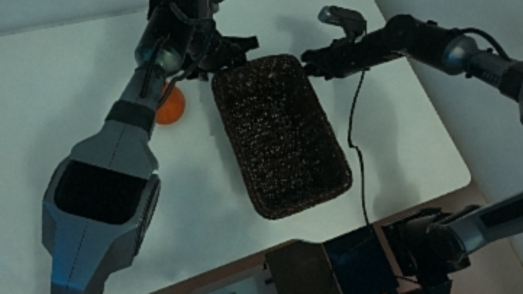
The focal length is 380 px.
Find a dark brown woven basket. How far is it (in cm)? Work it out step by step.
Position in the image: (339, 170)
Edge pixels: (253, 59), (309, 208)
Apparent size = sqrt((309 - 253)**2 + (208 - 59)**2) = 159 px
Physical size ~ 30.4 cm
Distance from the camera = focal length * physical size / apparent size = 380 * 30.4 / 159 = 72.7 cm
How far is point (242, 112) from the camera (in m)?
0.80
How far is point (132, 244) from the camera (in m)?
0.35
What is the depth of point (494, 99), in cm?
80.7
